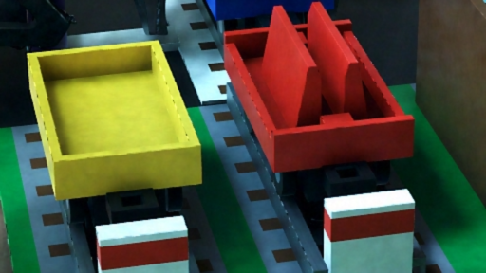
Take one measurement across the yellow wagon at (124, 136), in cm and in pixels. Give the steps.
Actual size ~ 5.8 cm
Opposite edges: (45, 155), (191, 121)
Size in pixels = sqrt((191 - 45)**2 + (155 - 121)**2) = 150 px
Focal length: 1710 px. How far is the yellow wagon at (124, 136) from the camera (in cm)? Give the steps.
Depth = focal length * actual size / size in pixels = 1710 * 5.8 / 150 = 66.1 cm
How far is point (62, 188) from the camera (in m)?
0.641
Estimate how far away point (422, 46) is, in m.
0.759
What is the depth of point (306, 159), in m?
0.660
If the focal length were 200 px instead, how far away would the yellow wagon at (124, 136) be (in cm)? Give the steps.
Depth = focal length * actual size / size in pixels = 200 * 5.8 / 150 = 7.7 cm
